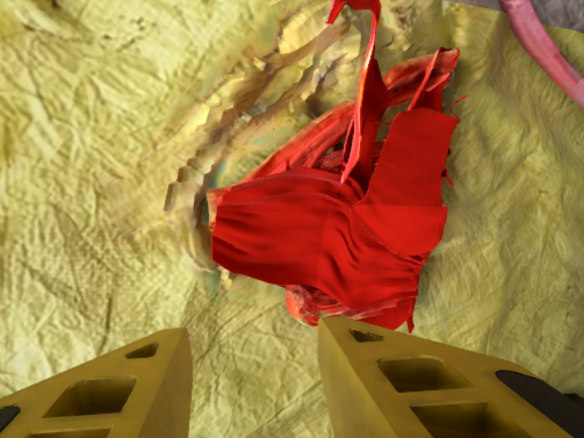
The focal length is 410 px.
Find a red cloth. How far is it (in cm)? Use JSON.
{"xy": [251, 219], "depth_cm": 19.1}
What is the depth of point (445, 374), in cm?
6.5
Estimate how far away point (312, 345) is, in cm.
24.4
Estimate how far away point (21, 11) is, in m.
0.157
